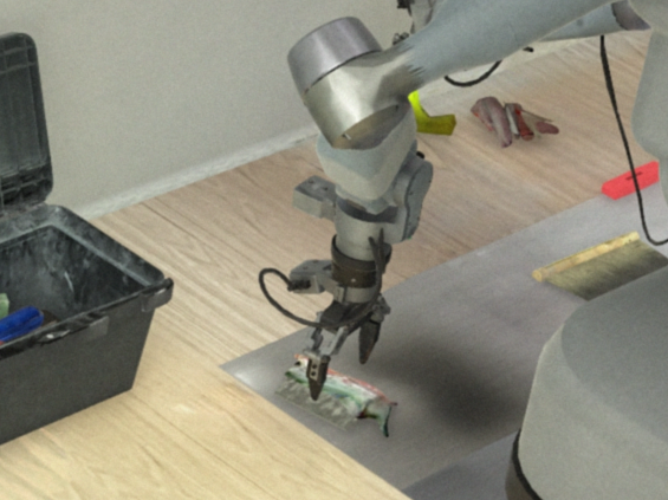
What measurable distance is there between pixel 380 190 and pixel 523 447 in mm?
319

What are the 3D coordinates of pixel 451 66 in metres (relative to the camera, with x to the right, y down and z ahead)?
(0.112, -0.175, 2.487)

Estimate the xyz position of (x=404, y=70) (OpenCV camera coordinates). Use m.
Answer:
(0.067, -0.171, 2.471)

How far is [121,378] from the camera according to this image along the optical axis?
2.962m

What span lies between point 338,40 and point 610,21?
74.5cm

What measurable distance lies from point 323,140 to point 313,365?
15.11 inches

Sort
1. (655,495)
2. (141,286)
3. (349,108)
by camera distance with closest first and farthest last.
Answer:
1. (349,108)
2. (655,495)
3. (141,286)

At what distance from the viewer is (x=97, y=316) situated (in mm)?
2842

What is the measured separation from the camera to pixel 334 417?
9.838 feet

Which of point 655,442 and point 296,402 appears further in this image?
point 296,402

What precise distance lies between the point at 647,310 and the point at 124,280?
601 mm

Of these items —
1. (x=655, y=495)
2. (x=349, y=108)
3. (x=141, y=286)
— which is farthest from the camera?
(x=141, y=286)

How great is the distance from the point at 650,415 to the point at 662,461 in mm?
51

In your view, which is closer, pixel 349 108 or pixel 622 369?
pixel 349 108

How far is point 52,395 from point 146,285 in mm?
169

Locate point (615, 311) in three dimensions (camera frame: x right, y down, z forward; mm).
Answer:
(301, 66, 2785)

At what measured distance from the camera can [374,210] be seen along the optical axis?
285.1 centimetres

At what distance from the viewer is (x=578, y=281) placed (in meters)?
3.352

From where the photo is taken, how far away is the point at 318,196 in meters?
2.910

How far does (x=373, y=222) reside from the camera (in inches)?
112.77

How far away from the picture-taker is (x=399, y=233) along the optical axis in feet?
9.404

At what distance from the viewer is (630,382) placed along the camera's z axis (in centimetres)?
266.9
